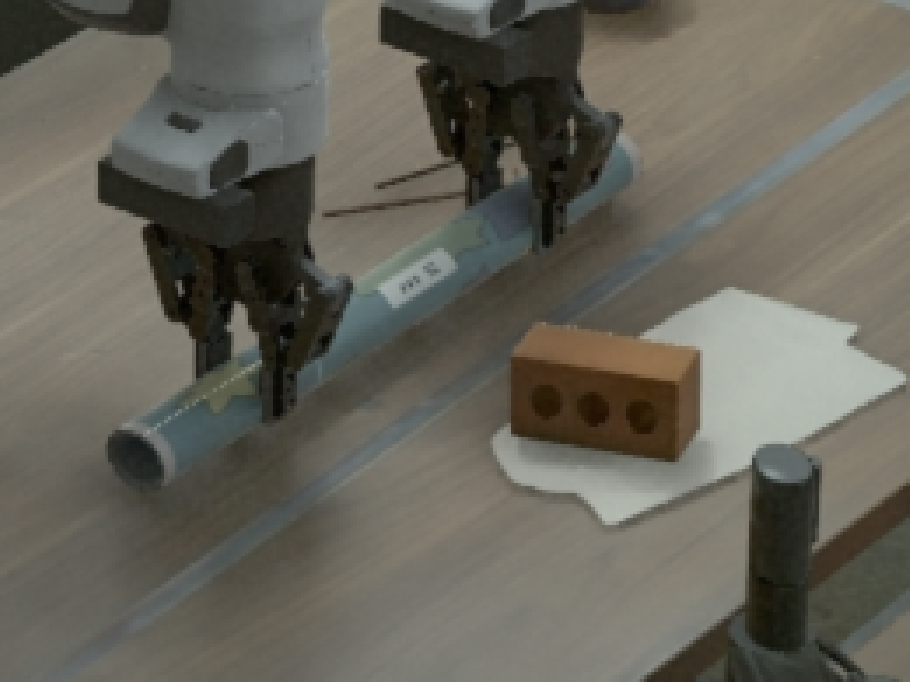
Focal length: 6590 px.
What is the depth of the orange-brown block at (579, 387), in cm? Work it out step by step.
Real size ≈ 10.8 cm
Opposite edges: (511, 376), (699, 408)
Size in pixels = √((699 - 511)² + (408 - 376)²) = 191 px
Distance from the camera = focal length · real size / size in pixels = 6590 · 10.8 / 191 = 372.6 cm
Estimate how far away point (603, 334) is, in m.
3.735
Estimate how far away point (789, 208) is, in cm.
398.9
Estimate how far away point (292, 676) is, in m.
3.529
